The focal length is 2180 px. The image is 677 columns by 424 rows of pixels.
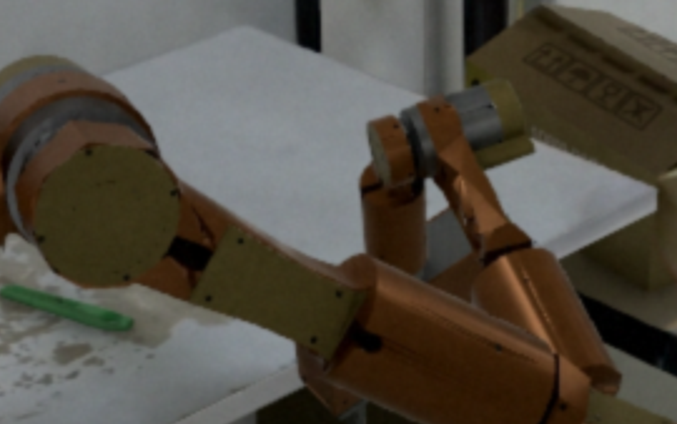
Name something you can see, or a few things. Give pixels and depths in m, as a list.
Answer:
- green cutter (76, 314): 1.880 m

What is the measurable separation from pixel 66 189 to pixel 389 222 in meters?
0.47

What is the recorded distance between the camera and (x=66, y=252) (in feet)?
3.34

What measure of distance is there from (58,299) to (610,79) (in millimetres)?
724

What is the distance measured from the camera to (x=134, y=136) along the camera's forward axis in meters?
1.03

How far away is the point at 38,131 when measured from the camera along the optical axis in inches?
41.21

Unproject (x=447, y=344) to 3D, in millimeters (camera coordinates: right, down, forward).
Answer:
(54, 66, 1086)

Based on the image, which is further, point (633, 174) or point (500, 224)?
point (633, 174)

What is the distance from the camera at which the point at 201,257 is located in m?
1.07

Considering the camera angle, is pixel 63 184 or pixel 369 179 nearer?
pixel 63 184

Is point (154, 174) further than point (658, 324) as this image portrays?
No

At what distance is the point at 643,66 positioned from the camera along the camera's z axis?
2.33m

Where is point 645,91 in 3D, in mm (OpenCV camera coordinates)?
(323, -127, 2296)

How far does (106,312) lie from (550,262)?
0.64 m

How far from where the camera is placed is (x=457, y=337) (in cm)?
109.0

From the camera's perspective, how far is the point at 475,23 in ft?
8.92

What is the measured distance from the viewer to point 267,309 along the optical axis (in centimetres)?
105.9

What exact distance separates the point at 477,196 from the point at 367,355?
325mm
